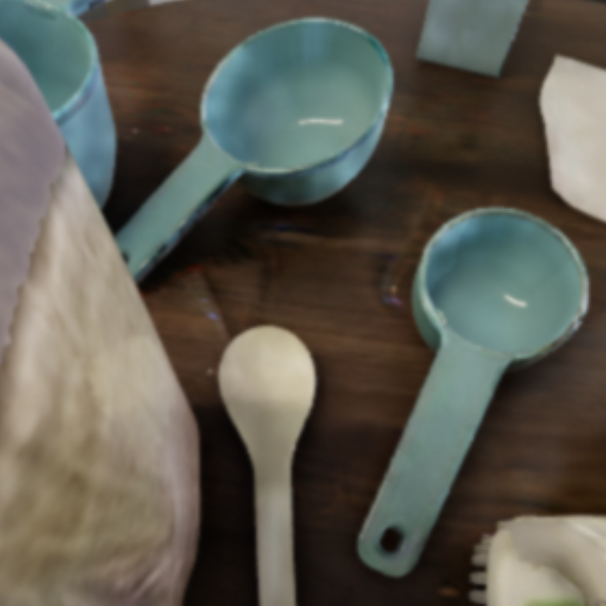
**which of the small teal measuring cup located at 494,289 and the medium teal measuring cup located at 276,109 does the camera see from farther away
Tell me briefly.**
The medium teal measuring cup, I'd say.

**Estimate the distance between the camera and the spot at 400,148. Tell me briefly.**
Roughly 27.4 centimeters from the viewpoint.

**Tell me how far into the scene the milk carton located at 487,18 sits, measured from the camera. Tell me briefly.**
Close to 30.5 centimeters.

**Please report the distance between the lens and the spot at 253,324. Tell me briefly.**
19.0 centimeters from the camera.

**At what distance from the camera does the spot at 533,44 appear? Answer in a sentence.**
Its depth is about 34.7 centimeters.

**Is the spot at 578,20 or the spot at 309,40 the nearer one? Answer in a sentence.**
The spot at 309,40 is closer to the camera.

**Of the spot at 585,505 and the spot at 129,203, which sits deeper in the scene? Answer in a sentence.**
The spot at 129,203 is the more distant one.

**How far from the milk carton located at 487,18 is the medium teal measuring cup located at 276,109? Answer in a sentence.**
It comes to 13.0 centimeters.

